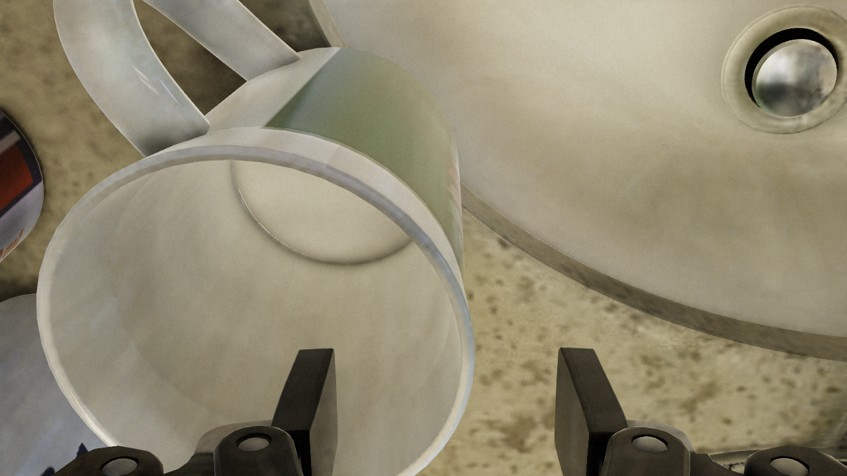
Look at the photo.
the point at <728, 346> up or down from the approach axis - Down.
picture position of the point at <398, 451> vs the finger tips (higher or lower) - Lower.
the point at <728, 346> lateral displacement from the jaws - 0.101 meters to the right.
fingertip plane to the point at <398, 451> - 0.017 meters.
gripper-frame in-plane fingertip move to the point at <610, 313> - 0.060 meters to the right, 0.028 meters down.
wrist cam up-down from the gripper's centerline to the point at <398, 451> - 0.024 meters down.
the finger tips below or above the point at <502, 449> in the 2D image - Above.
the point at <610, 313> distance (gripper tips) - 0.135 meters.
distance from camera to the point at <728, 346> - 0.300 meters.
